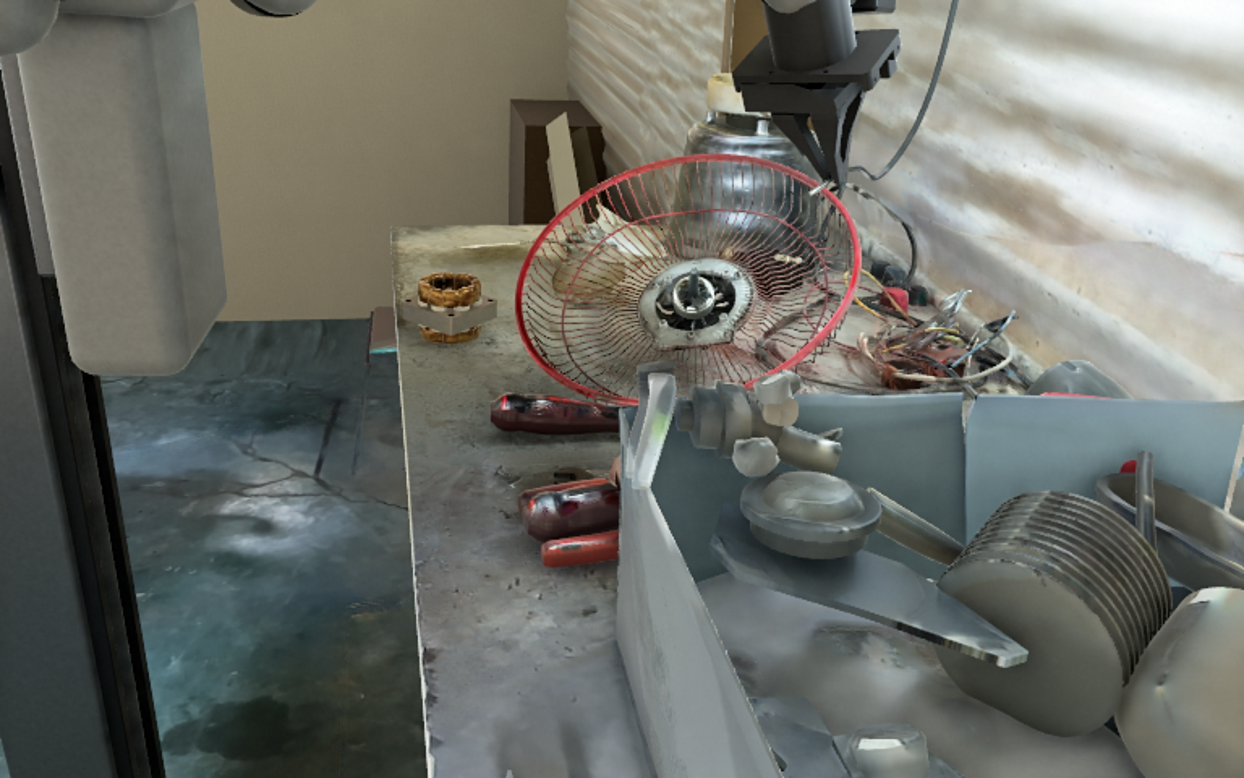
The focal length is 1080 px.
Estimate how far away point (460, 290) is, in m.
0.915
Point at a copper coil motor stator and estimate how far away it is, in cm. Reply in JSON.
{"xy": [455, 295], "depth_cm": 91.3}
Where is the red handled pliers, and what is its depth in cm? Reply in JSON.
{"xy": [566, 556], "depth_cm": 63.1}
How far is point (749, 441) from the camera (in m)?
0.496
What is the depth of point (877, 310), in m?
1.056
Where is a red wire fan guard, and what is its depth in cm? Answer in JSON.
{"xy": [689, 318], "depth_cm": 89.9}
